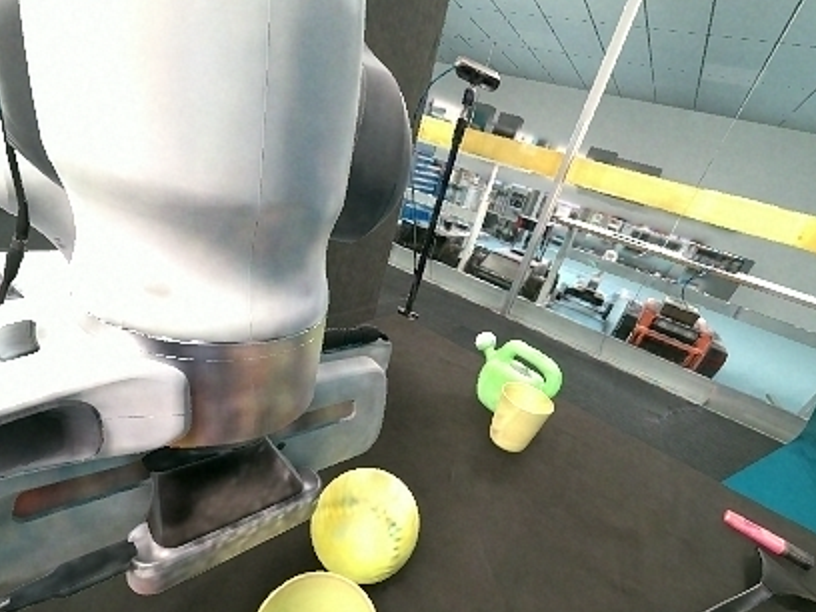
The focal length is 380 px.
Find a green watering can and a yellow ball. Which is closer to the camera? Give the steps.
Green watering can: at (497, 373), depth ≈ 61.1 cm
Yellow ball: at (353, 525), depth ≈ 29.1 cm
Depths: 29.1 < 61.1
Closer: yellow ball
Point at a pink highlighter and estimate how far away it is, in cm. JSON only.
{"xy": [775, 541], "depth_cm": 51.5}
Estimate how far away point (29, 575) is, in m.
0.144
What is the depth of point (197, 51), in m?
0.082
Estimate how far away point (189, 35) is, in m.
0.080
